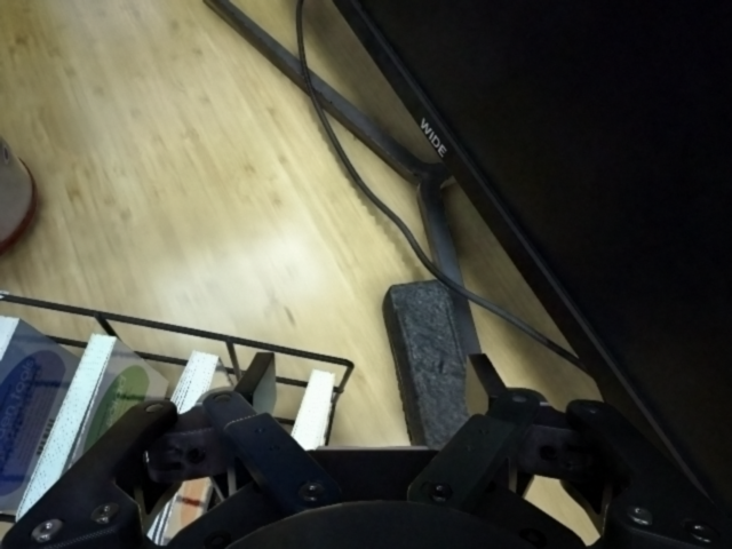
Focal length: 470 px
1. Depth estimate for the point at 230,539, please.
approx. 92 millimeters
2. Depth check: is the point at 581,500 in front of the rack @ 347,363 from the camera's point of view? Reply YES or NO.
YES
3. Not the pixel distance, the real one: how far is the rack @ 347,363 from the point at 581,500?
approx. 138 millimeters
